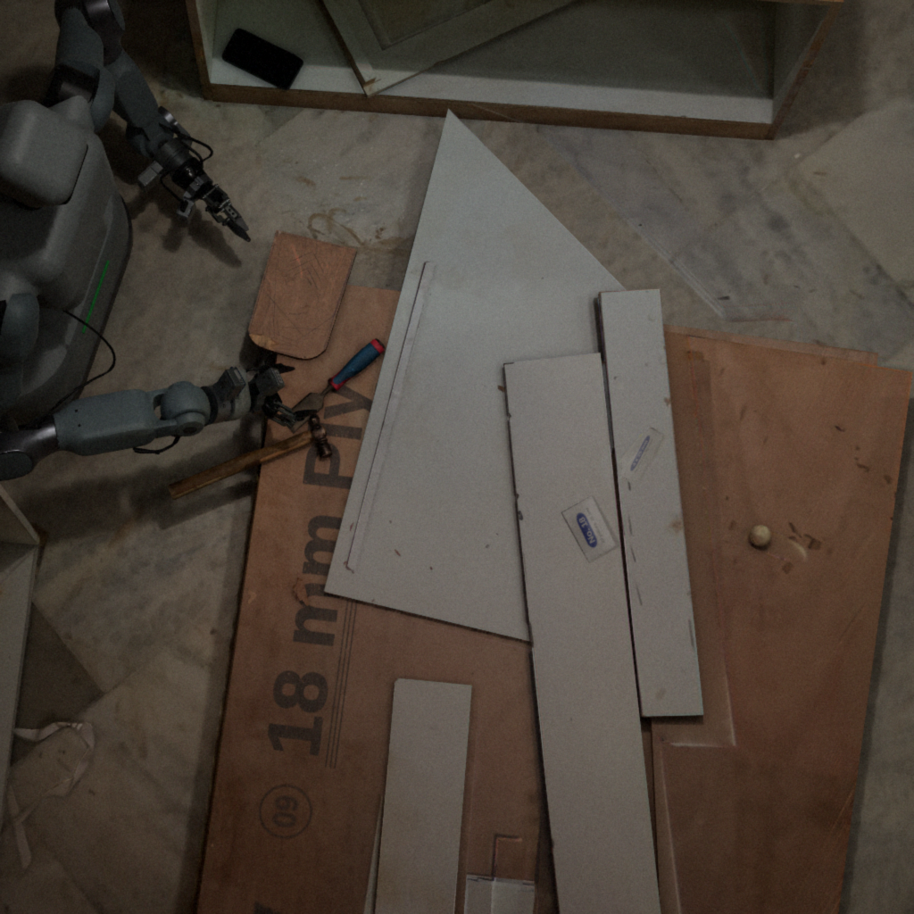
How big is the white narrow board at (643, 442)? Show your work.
Real span ≈ 87.3 cm
Endpoints: (627, 290), (672, 716)
Apparent span = √((672 - 627)² + (716 - 290)²) = 428 px
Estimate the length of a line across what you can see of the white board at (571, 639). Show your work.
Real span ≈ 19.7 cm
Endpoints: (532, 643), (631, 633)
Apparent span = √((631 - 532)² + (643 - 633)²) = 100 px
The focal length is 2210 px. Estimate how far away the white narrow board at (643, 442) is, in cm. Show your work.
Depth = focal length × real span / apparent span = 2210 × 87.3 / 428 = 450.8 cm
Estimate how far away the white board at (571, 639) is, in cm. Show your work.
Depth = focal length × real span / apparent span = 2210 × 19.7 / 100 = 435.4 cm
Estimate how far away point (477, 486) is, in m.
4.46
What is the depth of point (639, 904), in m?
4.25
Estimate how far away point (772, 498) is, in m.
4.47
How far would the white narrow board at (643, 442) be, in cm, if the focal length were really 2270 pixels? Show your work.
Depth = focal length × real span / apparent span = 2270 × 87.3 / 428 = 463.0 cm
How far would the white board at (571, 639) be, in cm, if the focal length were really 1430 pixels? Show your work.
Depth = focal length × real span / apparent span = 1430 × 19.7 / 100 = 281.7 cm
